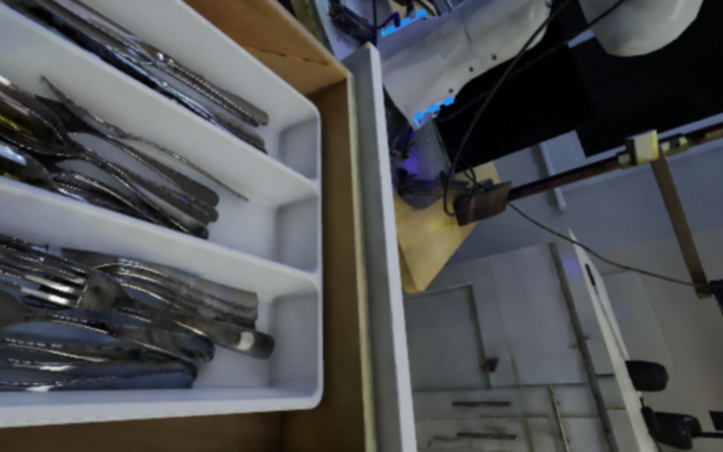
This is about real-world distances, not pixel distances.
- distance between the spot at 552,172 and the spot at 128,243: 179.5 cm.
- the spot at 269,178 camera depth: 32.9 cm.
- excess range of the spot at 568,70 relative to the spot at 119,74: 53.3 cm.
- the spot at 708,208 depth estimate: 140.2 cm.
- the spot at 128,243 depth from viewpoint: 21.4 cm.
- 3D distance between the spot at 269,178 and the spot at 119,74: 13.9 cm.
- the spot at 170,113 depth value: 24.8 cm.
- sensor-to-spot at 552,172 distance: 170.5 cm.
